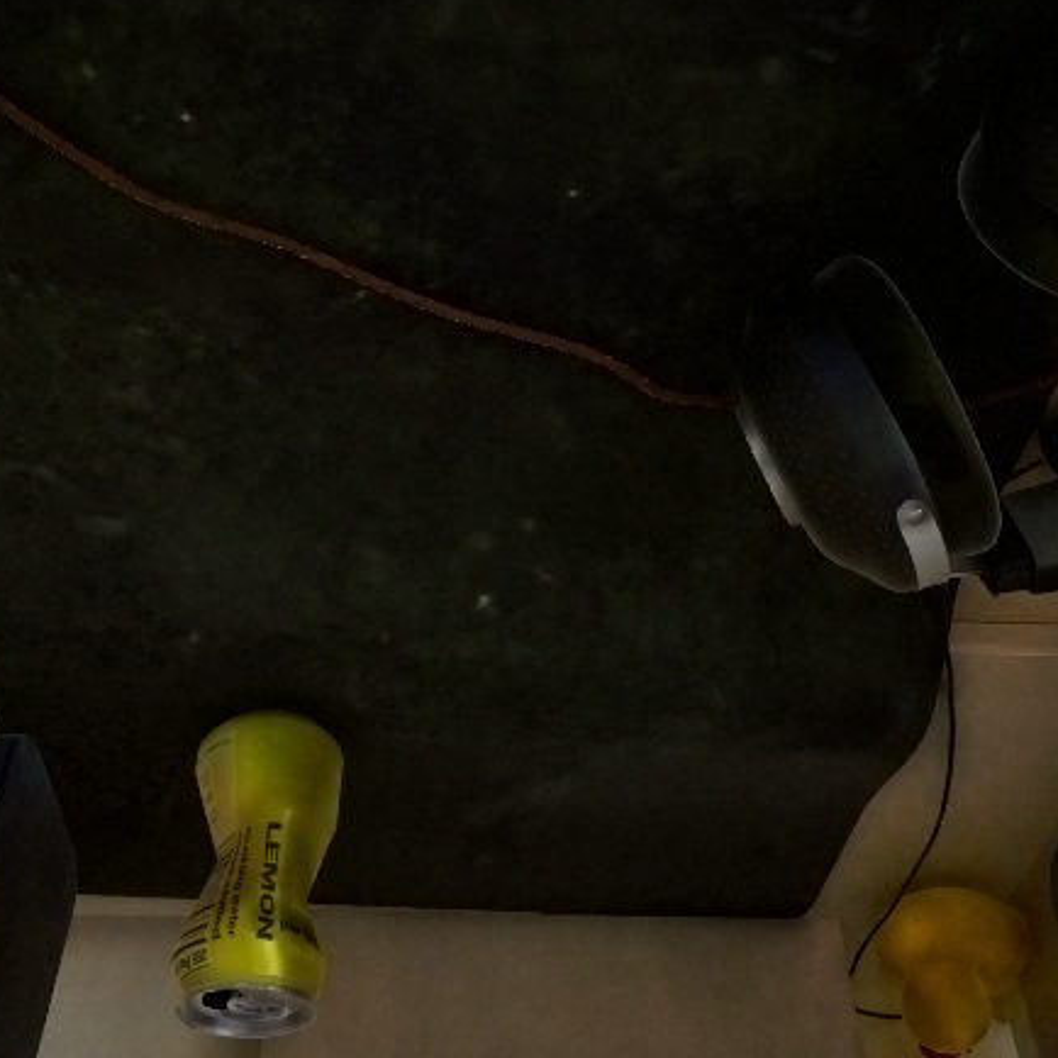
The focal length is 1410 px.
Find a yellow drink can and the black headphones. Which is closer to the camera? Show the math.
Yellow drink can: pixel (281, 759), depth ≈ 58.2 cm
Black headphones: pixel (837, 405), depth ≈ 40.4 cm
Comparison: 40.4 < 58.2
Closer to the camera: black headphones
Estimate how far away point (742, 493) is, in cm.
54.2
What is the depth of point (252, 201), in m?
0.45
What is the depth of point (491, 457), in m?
0.53
